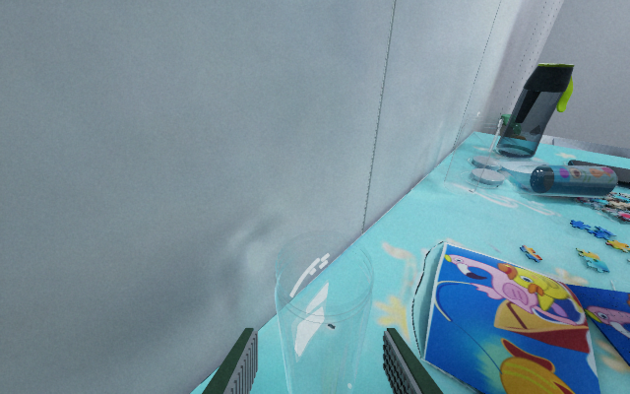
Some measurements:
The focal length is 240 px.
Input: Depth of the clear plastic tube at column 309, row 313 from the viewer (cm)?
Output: Roughly 9.1 centimeters.
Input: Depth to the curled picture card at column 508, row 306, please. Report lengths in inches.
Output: Somewhere near 7.8 inches.
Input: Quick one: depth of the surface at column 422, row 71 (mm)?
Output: Maybe 271 millimeters.
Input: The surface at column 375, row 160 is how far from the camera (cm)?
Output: Roughly 26.1 centimeters from the viewpoint.
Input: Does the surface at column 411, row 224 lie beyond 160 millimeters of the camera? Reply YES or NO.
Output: YES
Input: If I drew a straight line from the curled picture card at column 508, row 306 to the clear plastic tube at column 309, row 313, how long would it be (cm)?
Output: Approximately 20.0 centimeters.
